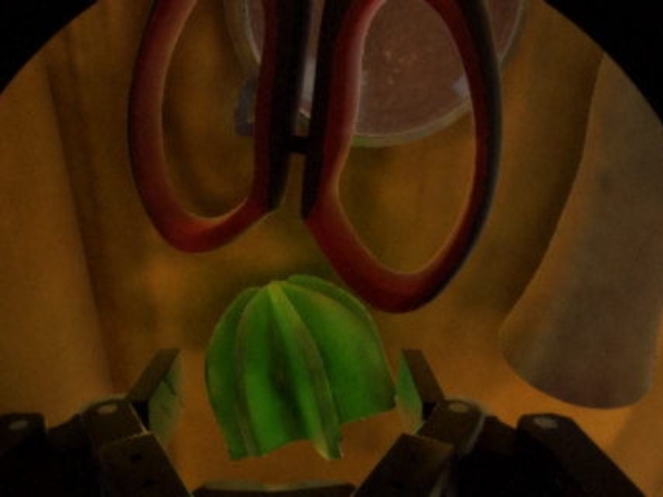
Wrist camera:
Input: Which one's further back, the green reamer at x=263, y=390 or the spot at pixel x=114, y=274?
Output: The spot at pixel x=114, y=274.
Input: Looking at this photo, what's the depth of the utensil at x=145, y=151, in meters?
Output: 0.143 m.
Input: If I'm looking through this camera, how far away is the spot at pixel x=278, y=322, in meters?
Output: 0.169 m.
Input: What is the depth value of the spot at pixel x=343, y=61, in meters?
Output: 0.116 m.
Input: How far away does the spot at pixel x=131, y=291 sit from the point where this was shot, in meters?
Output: 0.194 m.
